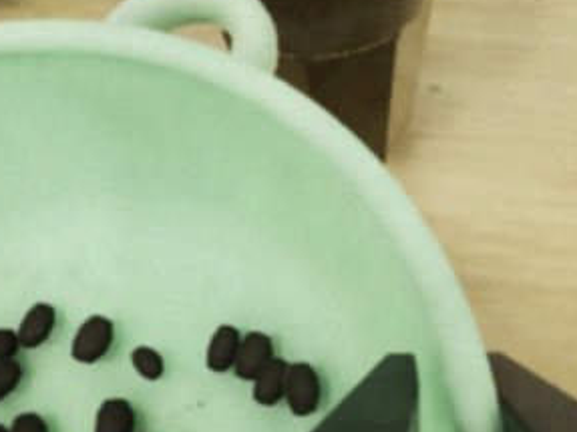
lens-to-spot at (507, 101) distance (metres):
0.266
the spot at (123, 67) depth value (metres):
0.131
deeper object, the spot at (346, 43) vs the spot at (67, 318):
spot at (346, 43)
the spot at (111, 248) distance from lens (metres):
0.166
the spot at (23, 107) camera depth (metres):
0.147
lens-to-spot at (256, 213) distance (metres):
0.147
